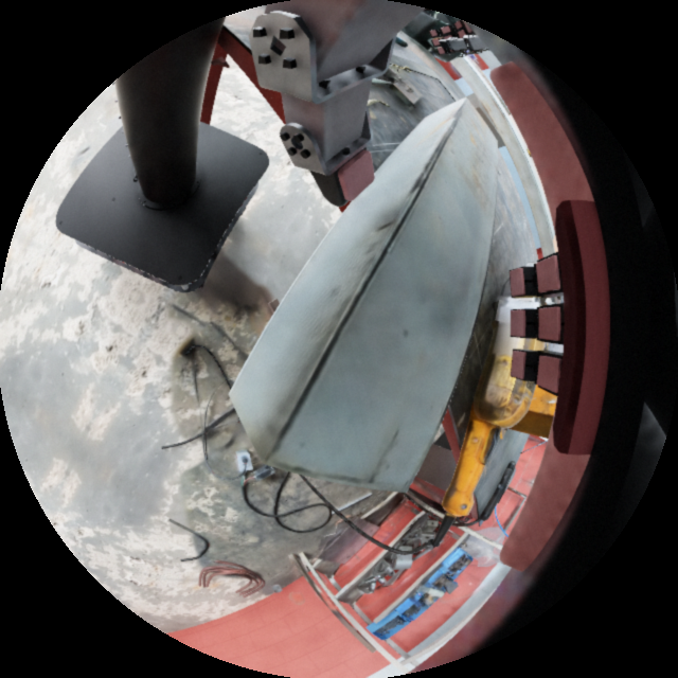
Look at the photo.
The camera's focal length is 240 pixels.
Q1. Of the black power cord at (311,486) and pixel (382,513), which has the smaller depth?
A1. The black power cord at (311,486), I think.

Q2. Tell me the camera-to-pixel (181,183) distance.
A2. Looks like 41.2cm.

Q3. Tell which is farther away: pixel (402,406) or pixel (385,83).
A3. The more distant is pixel (385,83).

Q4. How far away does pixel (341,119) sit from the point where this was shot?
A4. The depth is 6.0cm.

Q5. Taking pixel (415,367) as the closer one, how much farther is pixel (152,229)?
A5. Just about 33.1cm.

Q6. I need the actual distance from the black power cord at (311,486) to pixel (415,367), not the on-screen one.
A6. Best guess: 56.6cm.

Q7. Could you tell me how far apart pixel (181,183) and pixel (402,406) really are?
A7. 67.6cm or so.

